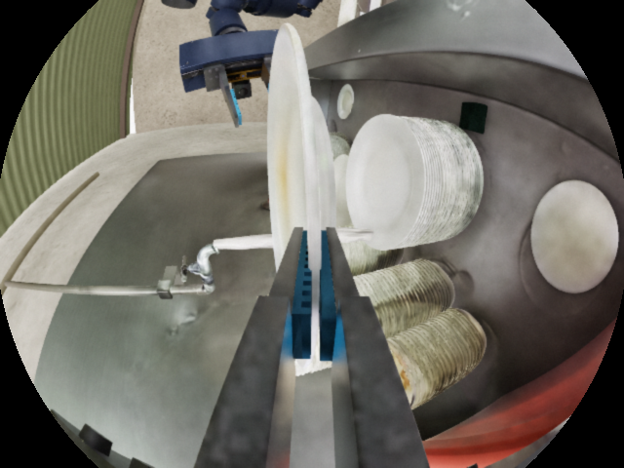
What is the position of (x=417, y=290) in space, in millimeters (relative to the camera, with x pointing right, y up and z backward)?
(174, -92, -322)

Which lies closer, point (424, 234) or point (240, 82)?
point (240, 82)

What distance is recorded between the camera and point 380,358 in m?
0.025

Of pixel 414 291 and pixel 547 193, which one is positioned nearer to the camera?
pixel 547 193

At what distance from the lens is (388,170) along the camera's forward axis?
1.197 feet

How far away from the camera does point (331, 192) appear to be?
10.0 centimetres

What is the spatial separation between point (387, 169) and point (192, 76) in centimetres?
34.3

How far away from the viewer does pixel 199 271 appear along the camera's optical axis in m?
0.352

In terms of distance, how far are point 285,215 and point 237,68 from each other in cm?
20.8

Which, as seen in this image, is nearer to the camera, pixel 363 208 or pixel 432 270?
pixel 432 270

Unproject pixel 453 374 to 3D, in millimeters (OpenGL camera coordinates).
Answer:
(208, -206, -225)

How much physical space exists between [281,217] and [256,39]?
25.8 centimetres

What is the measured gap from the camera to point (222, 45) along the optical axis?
7.67 inches

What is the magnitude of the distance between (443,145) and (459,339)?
29.8 cm

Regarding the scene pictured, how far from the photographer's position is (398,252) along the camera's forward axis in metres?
0.477

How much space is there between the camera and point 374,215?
1.380 ft

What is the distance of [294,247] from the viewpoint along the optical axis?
69 millimetres
